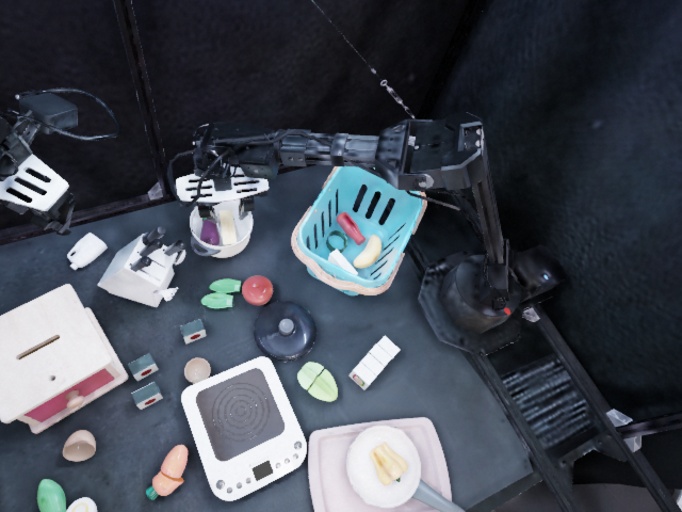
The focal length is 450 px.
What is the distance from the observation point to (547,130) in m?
0.815

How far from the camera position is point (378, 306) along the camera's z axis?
2.898 feet

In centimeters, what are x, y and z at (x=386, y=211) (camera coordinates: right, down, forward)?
(9.8, -9.6, 99.2)

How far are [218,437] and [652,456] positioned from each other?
742 mm

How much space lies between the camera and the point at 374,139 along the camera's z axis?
1.988 ft

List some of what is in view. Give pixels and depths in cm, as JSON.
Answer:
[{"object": "pale yellow toy food", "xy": [228, 239], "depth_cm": 85.1}, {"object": "wooden drawer box", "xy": [42, 354], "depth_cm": 62.4}, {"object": "dark round cookware", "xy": [281, 337], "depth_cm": 80.1}, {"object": "white toy stove", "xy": [238, 460], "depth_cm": 67.6}, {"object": "toy pan", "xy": [364, 488], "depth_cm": 71.6}]

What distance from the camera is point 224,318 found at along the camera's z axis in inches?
31.98

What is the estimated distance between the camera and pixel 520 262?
2.971 ft

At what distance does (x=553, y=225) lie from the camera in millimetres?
927

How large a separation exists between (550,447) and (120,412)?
2.396ft

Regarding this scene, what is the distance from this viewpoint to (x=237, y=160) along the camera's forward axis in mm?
643

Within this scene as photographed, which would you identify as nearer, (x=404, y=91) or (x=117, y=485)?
(x=117, y=485)

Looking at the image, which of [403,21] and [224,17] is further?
[403,21]

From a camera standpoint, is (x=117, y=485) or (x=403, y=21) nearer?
(x=117, y=485)

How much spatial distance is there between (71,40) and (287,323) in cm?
52.6

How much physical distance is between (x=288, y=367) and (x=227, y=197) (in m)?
0.310

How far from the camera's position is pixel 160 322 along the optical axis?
78.6 cm

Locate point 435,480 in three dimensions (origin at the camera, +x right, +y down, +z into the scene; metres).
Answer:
(0.153, 0.365, 0.745)
